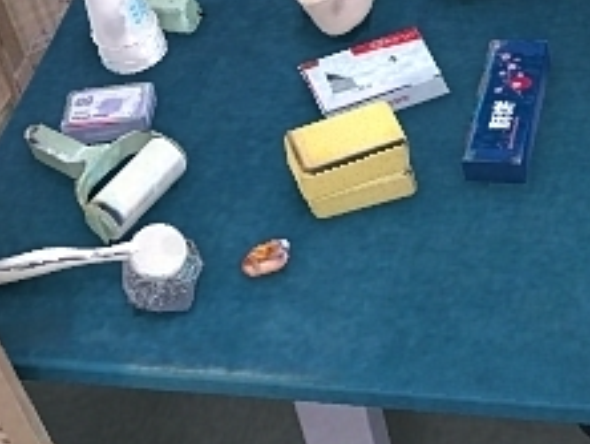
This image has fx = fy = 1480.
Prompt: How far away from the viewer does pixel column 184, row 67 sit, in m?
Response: 1.58m.

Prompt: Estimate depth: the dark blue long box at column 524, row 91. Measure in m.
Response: 1.41m.

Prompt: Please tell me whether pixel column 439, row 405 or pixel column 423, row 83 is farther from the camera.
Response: Pixel column 423, row 83.

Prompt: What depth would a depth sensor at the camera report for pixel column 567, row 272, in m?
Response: 1.29m.

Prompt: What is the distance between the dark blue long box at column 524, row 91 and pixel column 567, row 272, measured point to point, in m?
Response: 0.21m.

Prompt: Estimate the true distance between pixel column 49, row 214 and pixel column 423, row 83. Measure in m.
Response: 0.39m.

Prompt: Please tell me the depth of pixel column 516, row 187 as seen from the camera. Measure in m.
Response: 1.37m.

